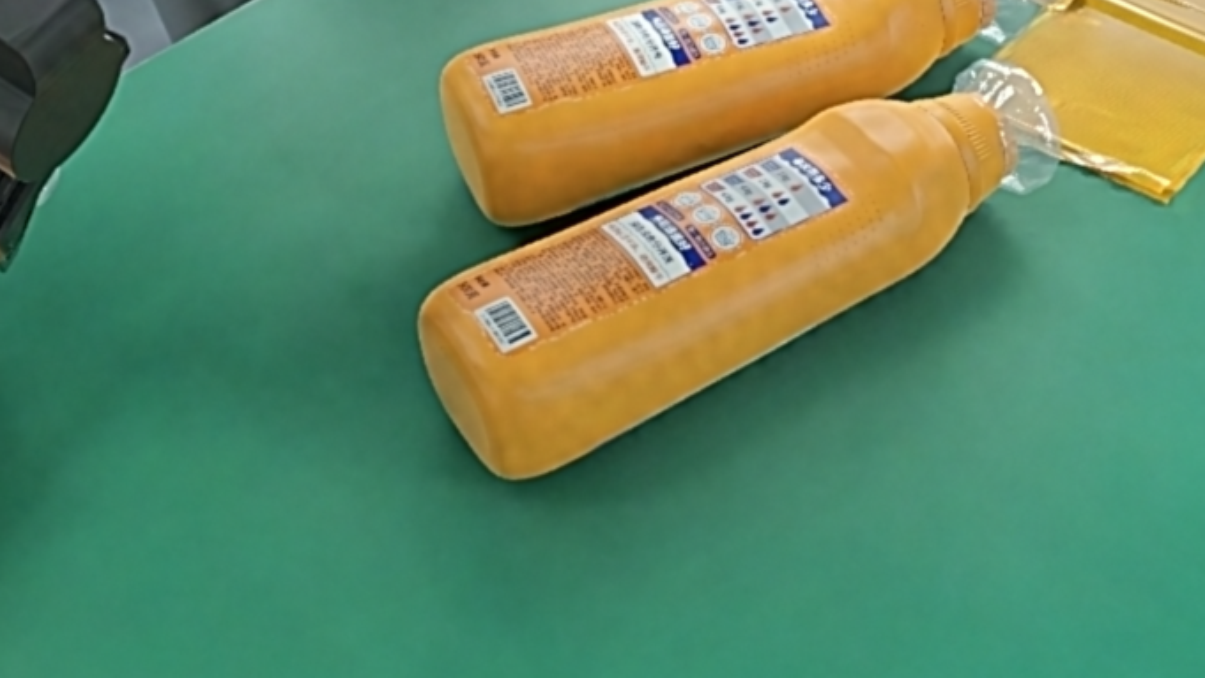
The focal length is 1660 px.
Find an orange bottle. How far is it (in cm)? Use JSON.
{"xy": [547, 374], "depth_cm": 63.4}
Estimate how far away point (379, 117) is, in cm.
85.4
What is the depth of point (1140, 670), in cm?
59.7
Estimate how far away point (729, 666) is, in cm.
60.9
